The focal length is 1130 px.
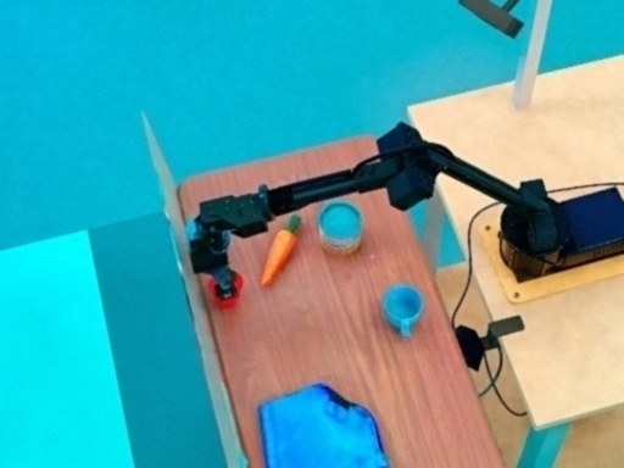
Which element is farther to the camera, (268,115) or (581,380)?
(268,115)

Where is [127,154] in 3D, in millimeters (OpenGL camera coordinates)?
(-438, 189, -2671)

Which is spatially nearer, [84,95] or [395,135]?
[395,135]

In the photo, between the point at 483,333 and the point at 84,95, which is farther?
the point at 84,95

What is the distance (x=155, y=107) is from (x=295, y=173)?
1.050 m

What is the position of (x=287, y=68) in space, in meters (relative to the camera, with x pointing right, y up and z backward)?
(-0.062, 0.409, -2.791)

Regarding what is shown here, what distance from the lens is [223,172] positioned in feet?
5.845

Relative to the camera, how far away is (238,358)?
63.42 inches

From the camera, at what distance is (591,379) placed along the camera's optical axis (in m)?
1.585

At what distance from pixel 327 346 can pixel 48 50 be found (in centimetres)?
154.4

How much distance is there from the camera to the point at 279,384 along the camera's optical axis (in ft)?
5.210

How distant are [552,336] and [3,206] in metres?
1.462

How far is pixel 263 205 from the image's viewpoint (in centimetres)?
144.1

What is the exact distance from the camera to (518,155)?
1789 millimetres

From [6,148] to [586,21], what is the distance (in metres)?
1.466

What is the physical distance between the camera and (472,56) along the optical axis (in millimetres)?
2791

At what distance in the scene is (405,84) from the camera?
275.2cm

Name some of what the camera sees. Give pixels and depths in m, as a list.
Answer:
- blue cup [405, 300]: 1.640 m
- can [326, 240]: 1.672 m
- orange carrot [282, 241]: 1.679 m
